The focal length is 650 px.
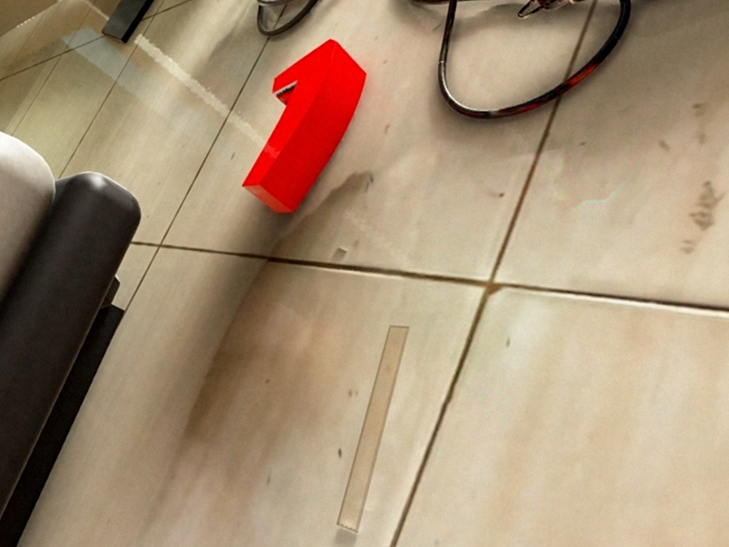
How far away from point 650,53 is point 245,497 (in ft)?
1.191

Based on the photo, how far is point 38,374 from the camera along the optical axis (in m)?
0.495

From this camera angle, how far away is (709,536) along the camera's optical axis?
245 millimetres

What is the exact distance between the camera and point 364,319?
1.369 ft

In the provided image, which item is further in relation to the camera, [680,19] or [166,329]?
[166,329]

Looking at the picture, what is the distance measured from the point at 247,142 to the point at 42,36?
1178 mm

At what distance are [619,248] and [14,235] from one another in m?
0.431

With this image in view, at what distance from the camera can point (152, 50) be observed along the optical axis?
3.135ft

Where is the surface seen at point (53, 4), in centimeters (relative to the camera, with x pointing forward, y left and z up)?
(162.5, 77.3, 66.8)

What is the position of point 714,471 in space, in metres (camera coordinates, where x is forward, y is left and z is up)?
(0.254, -0.139, -0.078)

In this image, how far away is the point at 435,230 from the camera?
415mm

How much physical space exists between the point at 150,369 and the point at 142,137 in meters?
0.379

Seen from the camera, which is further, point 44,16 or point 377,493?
point 44,16

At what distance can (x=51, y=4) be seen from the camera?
1.631 metres

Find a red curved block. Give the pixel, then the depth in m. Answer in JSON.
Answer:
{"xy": [305, 151], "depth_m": 0.513}

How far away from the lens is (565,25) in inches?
16.94

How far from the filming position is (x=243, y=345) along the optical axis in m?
0.485

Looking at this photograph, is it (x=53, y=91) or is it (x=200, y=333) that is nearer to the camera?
(x=200, y=333)
